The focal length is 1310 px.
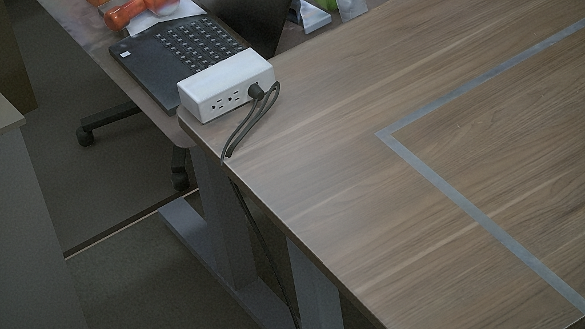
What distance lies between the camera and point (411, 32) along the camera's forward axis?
215.9 centimetres

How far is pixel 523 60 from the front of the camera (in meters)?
2.065

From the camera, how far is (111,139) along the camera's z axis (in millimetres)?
3437

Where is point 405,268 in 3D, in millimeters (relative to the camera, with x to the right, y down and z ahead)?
(153, 140, 1762)

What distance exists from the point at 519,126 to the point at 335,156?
0.278m

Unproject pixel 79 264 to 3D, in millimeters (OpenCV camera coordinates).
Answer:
(-510, 239, 3135)

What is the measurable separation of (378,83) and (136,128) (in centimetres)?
149.3

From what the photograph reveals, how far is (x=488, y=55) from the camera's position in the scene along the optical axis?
82.19 inches

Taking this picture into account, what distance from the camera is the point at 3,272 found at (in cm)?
273.2

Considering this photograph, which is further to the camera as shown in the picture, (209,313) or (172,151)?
(172,151)

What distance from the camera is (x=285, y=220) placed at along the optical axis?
73.29 inches

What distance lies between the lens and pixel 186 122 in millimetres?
2056

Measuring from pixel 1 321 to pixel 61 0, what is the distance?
71.5 cm

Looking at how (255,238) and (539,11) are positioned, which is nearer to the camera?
(539,11)

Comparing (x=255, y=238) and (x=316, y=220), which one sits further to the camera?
(x=255, y=238)

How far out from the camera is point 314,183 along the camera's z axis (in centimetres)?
191.2

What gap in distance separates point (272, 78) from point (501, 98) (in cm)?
36.1

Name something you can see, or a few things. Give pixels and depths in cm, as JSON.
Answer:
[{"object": "white power outlet box", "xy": [232, 73], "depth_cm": 205.6}, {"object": "pale blue-grey wedge", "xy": [309, 22], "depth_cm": 239.1}, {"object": "orange-red toy", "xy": [114, 22], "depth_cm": 242.0}, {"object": "black furniture leg", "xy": [99, 121], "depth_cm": 338.5}]
